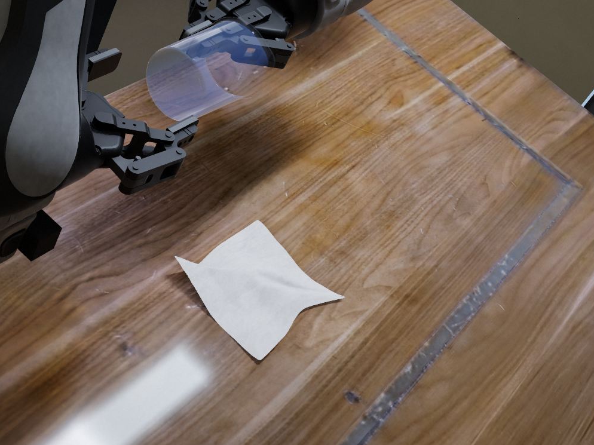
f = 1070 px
Please compare the spot at 496,48 and the translucent cup at pixel 228,45 and say which is nearer to the camera.

the translucent cup at pixel 228,45

i need the depth for the white tissue at pixel 233,298
A rough figure will do. Spell it out.

one hundred ten centimetres

Measure the straight-line distance from the translucent cup at pixel 228,45 to the white tissue at pixel 233,298. A rough figure will do. Spell it out.

twenty-eight centimetres

From where this photo was taken, how far away is the spot at 445,252? A rough figure will do. Spell it out.

one hundred thirty-one centimetres

What's the distance to the spot at 370,433 from the camera position? A rough figure will do. Spell it out.

one hundred six centimetres

From the viewpoint of this shot, is the spot at 496,73 under 270 centimetres away?

yep

